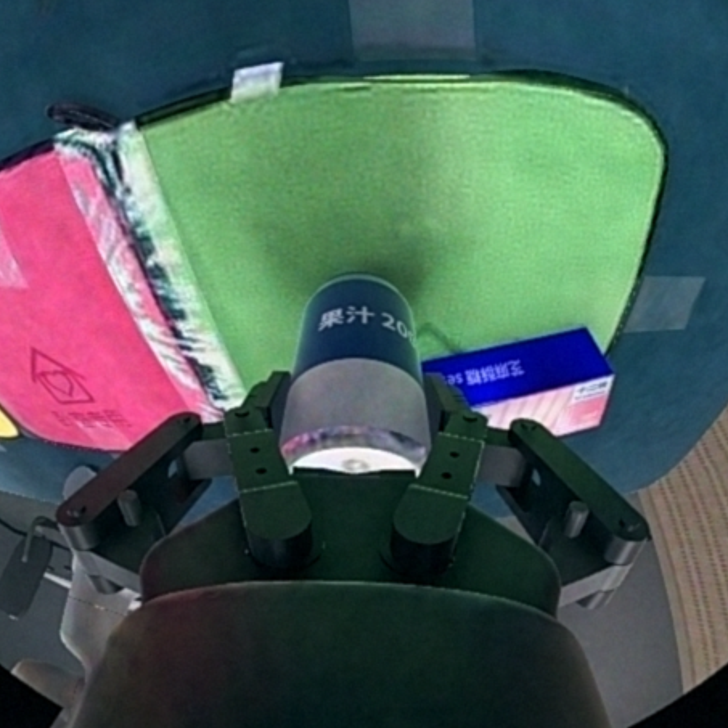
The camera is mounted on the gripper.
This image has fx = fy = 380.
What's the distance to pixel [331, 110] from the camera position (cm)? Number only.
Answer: 13.7
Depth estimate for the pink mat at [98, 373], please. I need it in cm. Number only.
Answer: 25.0
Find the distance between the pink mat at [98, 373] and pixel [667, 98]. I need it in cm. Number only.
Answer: 41.5
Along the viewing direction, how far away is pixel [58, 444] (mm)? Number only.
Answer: 334
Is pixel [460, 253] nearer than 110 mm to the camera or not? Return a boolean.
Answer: false
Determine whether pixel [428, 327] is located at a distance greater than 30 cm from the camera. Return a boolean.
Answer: false
